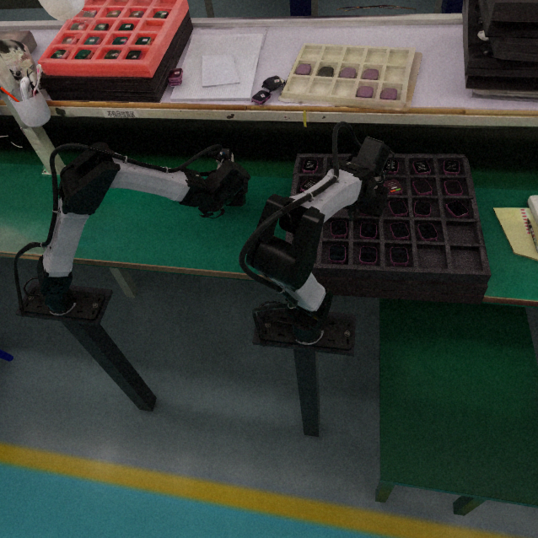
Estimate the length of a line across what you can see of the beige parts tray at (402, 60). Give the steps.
Real size ≈ 31.8 cm
Edge pixels: (290, 70), (416, 80)
Size in pixels = √((416 - 290)² + (80 - 70)²) = 126 px
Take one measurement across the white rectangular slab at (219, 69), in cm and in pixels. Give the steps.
Real size ≈ 9.1 cm
Edge pixels: (202, 71), (235, 69)
Size in pixels = √((235 - 202)² + (71 - 69)²) = 33 px
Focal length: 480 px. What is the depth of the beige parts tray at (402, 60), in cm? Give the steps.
Depth = focal length × real size / size in pixels = 480 × 31.8 / 126 = 121.1 cm
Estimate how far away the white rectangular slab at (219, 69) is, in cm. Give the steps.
Depth = focal length × real size / size in pixels = 480 × 9.1 / 33 = 132.4 cm
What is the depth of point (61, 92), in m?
1.301
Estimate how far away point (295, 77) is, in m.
1.255
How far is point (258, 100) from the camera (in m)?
1.206
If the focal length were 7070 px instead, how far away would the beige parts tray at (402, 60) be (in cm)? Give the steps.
Depth = focal length × real size / size in pixels = 7070 × 31.8 / 126 = 1784.3 cm
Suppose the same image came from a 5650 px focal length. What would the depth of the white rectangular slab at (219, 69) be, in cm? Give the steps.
Depth = focal length × real size / size in pixels = 5650 × 9.1 / 33 = 1558.0 cm
